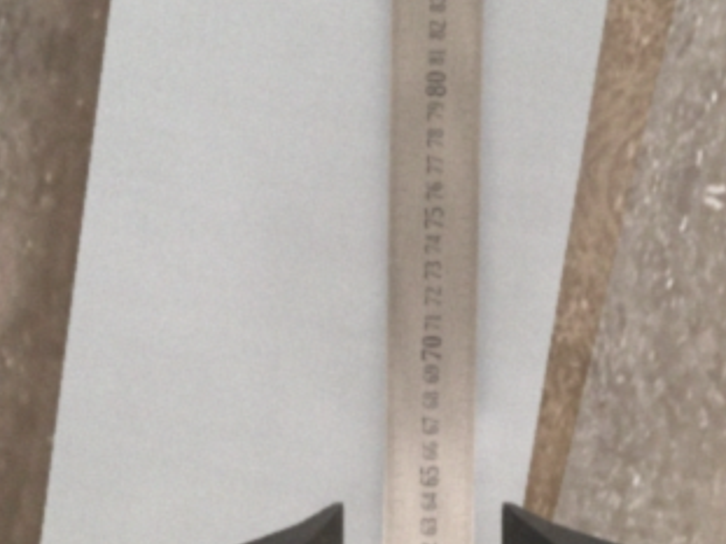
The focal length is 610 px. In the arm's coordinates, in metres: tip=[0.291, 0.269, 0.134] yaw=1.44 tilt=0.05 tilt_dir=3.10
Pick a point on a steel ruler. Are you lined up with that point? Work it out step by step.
Steel ruler: pixel (423, 538)
Where the gripper would land: (419, 449)
Offset right in the picture: about 0.002 m
Offset up in the picture: about -0.036 m
Picture right, in the arm's axes = (cos(yaw), sin(yaw)) = (cos(1.44), sin(1.44)) = (0.130, 0.991)
Picture up, in the arm's axes = (-sin(yaw), cos(yaw)) = (-0.991, 0.130)
Move = offset right * picture right + offset up * picture up = 0.002 * (0.130, 0.991) + (-0.036) * (-0.991, 0.130) = (0.036, -0.003) m
Target = tip + move = (0.291, 0.269) + (0.036, -0.003) = (0.327, 0.266) m
Length of the move = sqrt(0.036^2 + (-0.003)^2) = 0.036 m
Lined up (within 0.02 m)? 0.036 >= 0.02, so no
